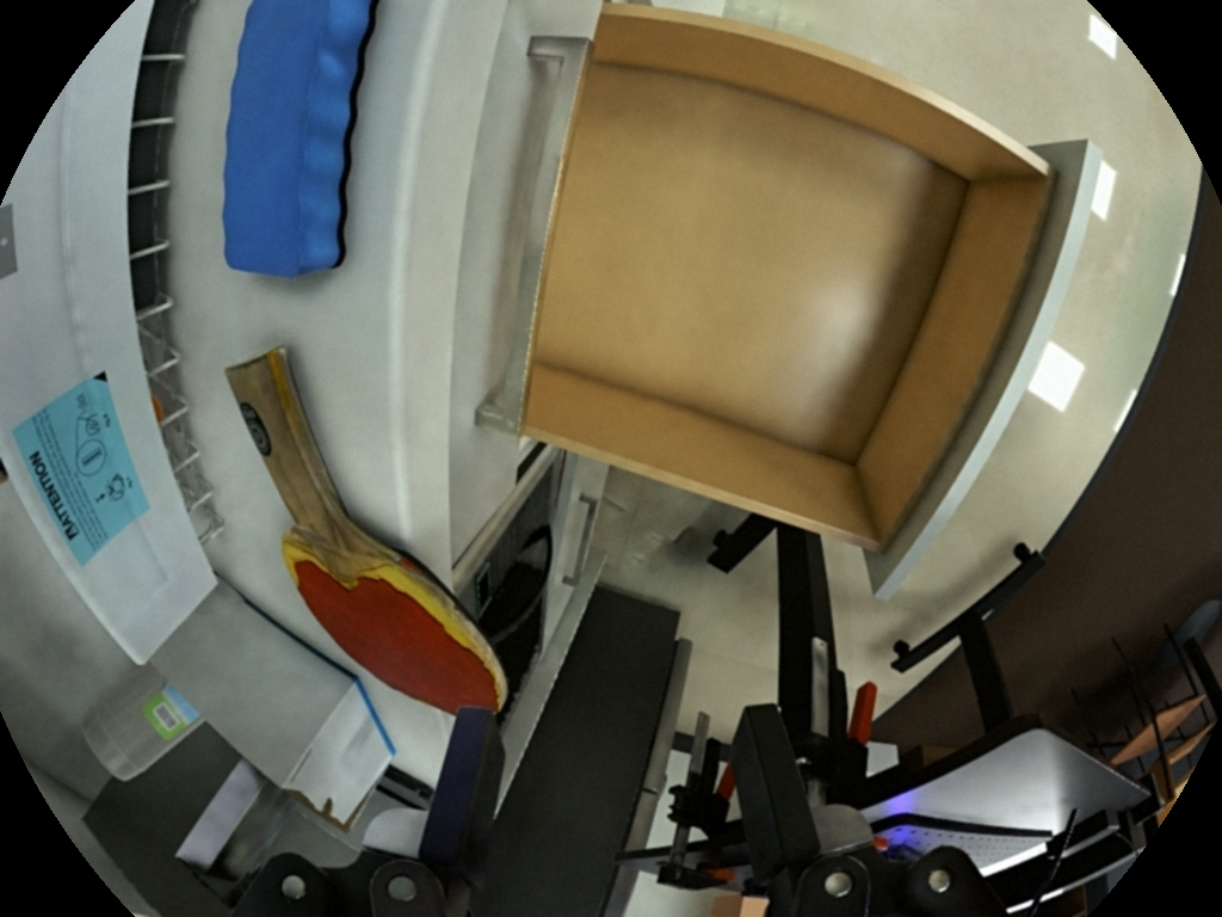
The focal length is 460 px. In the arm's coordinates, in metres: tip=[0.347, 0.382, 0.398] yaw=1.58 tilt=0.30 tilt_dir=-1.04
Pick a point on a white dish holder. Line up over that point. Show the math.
White dish holder: at (136, 548)
Going straight down, the gripper lands at: (720, 312)
Error right in the image ≈ -0.300 m
Error up in the image ≈ -0.032 m
Image right, in the arm's axes = (cos(yaw), sin(yaw)) = (cos(1.58), sin(1.58)) = (-0.009, 1.000)
Image up, in the arm's axes = (-sin(yaw), cos(yaw)) = (-1.000, -0.009)
Move = error right · image right + error up · image up = -0.300 · (-0.009, 1.000) + (-0.032) · (-1.000, -0.009) = (0.035, -0.300) m
New position = tip + move = (0.347, 0.382) + (0.035, -0.300) = (0.382, 0.082) m
Length of the move = √(0.035² + (-0.300)²) = 0.302 m
Lined up already (within 0.02 m)? 0.302 ≥ 0.02, so no
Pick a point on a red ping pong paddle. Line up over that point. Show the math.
Red ping pong paddle: at (400, 617)
Going straight down, the gripper lands at: (720, 312)
Error right in the image ≈ -0.126 m
Error up in the image ≈ -0.072 m
Image right, in the arm's axes = (cos(yaw), sin(yaw)) = (cos(1.58), sin(1.58)) = (-0.009, 1.000)
Image up, in the arm's axes = (-sin(yaw), cos(yaw)) = (-1.000, -0.009)
Move = error right · image right + error up · image up = -0.126 · (-0.009, 1.000) + (-0.072) · (-1.000, -0.009) = (0.073, -0.125) m
New position = tip + move = (0.347, 0.382) + (0.073, -0.125) = (0.420, 0.257) m
Length of the move = √(0.073² + (-0.125)²) = 0.145 m
Lined up already (within 0.02 m)? 0.145 ≥ 0.02, so no
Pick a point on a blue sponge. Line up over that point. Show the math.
Blue sponge: at (266, 147)
Going straight down, the gripper lands at: (720, 312)
Error right in the image ≈ -0.126 m
Error up in the image ≈ 0.138 m
Image right, in the arm's axes = (cos(yaw), sin(yaw)) = (cos(1.58), sin(1.58)) = (-0.009, 1.000)
Image up, in the arm's axes = (-sin(yaw), cos(yaw)) = (-1.000, -0.009)
Move = error right · image right + error up · image up = -0.126 · (-0.009, 1.000) + 0.138 · (-1.000, -0.009) = (-0.137, -0.127) m
New position = tip + move = (0.347, 0.382) + (-0.137, -0.127) = (0.210, 0.255) m
Length of the move = √((-0.137)² + (-0.127)²) = 0.187 m
Lined up already (within 0.02 m)? 0.187 ≥ 0.02, so no
